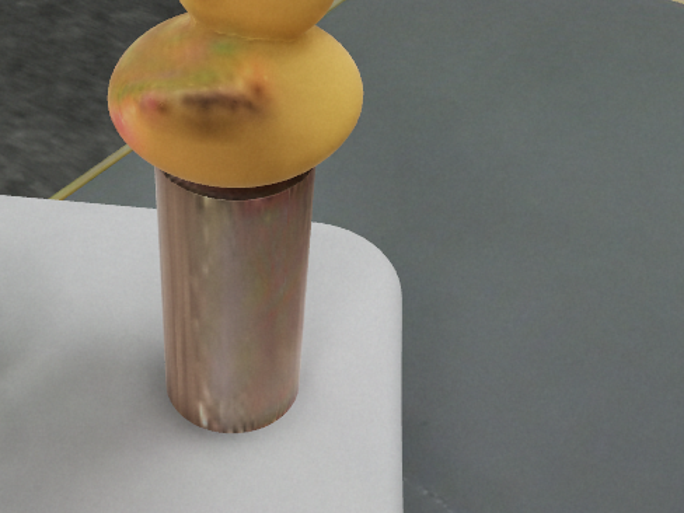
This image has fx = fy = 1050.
From where this photo was taken, how far away is the orange toy duck near 233,65? -> Close to 9.9 inches.
From where this photo was taken, how far away is the surface at 296,194? -> Close to 11.1 inches.
From where this photo was taken, how far away is the surface at 485,135? -> Close to 25.0 inches.
From where this photo was taken, how far away is the surface at 321,103? -> Close to 10.2 inches.
From where this photo was taken, how far away is the surface at 208,506? -> Close to 12.5 inches.
